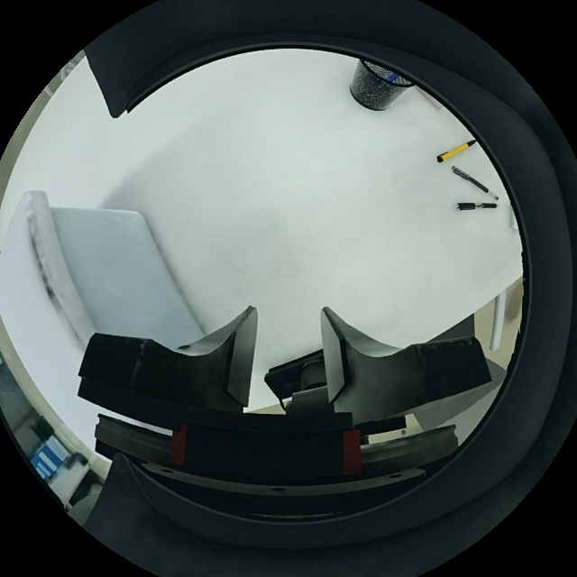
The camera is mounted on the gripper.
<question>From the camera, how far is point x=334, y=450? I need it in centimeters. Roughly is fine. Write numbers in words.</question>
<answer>three centimetres</answer>
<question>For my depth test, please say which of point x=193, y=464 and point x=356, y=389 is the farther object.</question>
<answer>point x=356, y=389</answer>
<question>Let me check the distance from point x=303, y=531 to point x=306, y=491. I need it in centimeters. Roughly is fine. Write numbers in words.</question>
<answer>two centimetres</answer>
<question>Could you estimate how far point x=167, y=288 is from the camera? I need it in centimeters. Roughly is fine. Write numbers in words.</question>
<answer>thirty-three centimetres</answer>
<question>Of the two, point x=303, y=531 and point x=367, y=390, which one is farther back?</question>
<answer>point x=367, y=390</answer>
